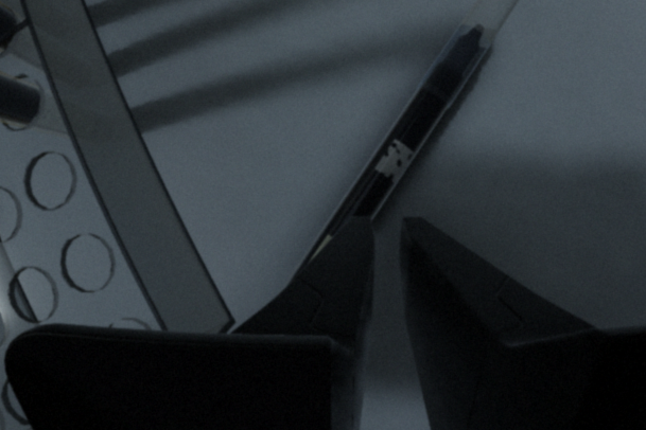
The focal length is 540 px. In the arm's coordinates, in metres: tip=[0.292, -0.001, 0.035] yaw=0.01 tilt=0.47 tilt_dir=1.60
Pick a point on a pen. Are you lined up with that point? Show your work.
Pen: pixel (390, 163)
Where the gripper would land: (375, 234)
Offset right in the picture ≈ 0.003 m
Offset up in the picture ≈ 0.018 m
Picture right, in the arm's axes = (cos(yaw), sin(yaw)) = (cos(0.01), sin(0.01)) = (1.000, 0.010)
Picture up, in the arm's axes = (-sin(yaw), cos(yaw)) = (-0.010, 1.000)
Move = offset right · picture right + offset up · picture up = 0.003 · (1.000, 0.010) + 0.018 · (-0.010, 1.000) = (0.003, 0.018) m
Target = tip + move = (0.292, -0.001) + (0.003, 0.018) = (0.295, 0.017) m
Length of the move = √(0.003² + 0.018²) = 0.018 m
Lined up (within 0.02 m)? 0.018 < 0.02, so yes
